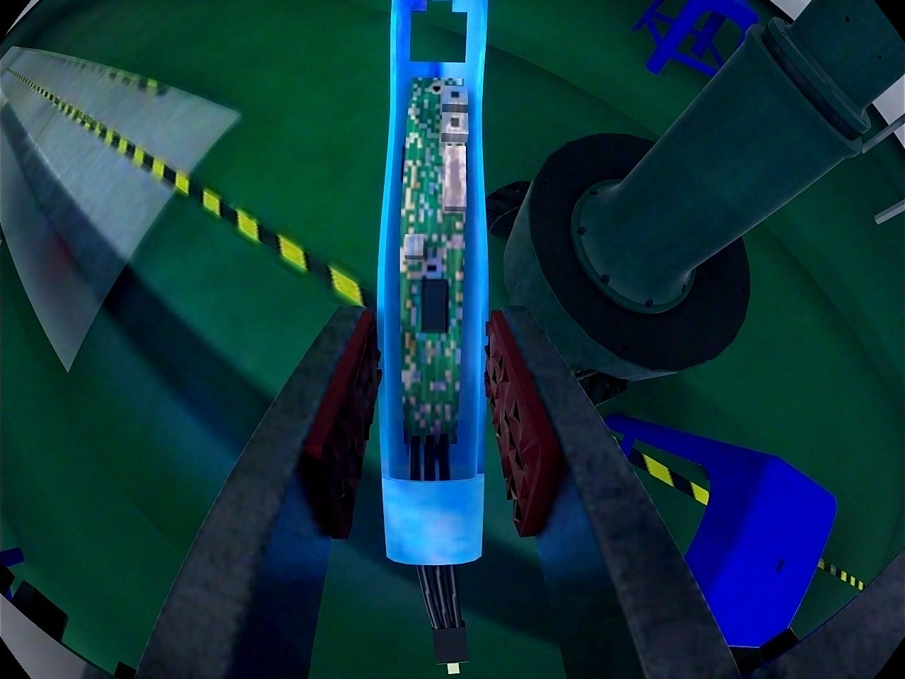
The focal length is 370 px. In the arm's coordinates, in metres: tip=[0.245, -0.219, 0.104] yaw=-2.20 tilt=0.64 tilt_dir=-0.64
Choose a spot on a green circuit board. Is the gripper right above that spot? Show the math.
Green circuit board: pixel (442, 238)
Where the gripper would land: (432, 350)
Error right in the picture ≈ 0.002 m
Error up in the picture ≈ 0.026 m
Picture right, in the arm's axes = (cos(yaw), sin(yaw)) = (cos(-2.20), sin(-2.20)) = (-0.589, -0.808)
Picture up, in the arm's axes = (-sin(yaw), cos(yaw)) = (0.808, -0.589)
Move = error right × picture right + error up × picture up = 0.002 × (-0.589, -0.808) + 0.026 × (0.808, -0.589) = (0.020, -0.017) m
Target = tip + move = (0.245, -0.219) + (0.020, -0.017) = (0.265, -0.236) m
Length of the move = √(0.020² + (-0.017)²) = 0.026 m
Lined up (within 0.02 m)? 0.026 ≥ 0.02, so no
